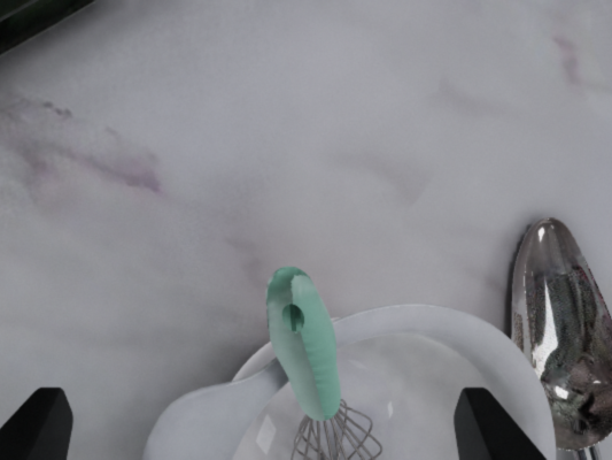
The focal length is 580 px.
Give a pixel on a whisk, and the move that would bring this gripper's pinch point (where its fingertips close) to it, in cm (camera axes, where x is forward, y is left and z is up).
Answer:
[289,296], offset (7.7, -0.3, 1.1)

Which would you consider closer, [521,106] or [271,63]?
[271,63]

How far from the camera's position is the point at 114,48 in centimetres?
34.5

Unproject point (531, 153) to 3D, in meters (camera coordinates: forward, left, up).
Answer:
(0.471, -0.181, 0.062)

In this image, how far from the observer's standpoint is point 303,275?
186 millimetres

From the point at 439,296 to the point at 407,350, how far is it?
0.080 metres

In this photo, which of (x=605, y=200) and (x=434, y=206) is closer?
(x=434, y=206)

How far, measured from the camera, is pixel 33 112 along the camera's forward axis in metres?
0.332

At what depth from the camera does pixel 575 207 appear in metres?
0.496

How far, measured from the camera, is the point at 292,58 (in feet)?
1.271

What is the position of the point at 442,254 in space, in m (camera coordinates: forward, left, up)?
(0.451, -0.106, -0.019)

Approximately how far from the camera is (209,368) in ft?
1.285

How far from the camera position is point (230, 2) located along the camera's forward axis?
368 mm

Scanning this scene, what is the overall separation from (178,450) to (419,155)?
0.275 meters

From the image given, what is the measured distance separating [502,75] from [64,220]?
13.27 inches

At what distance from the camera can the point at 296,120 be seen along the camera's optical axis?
39.4 centimetres

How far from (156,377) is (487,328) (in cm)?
21.2

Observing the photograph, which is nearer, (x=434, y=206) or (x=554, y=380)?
(x=434, y=206)
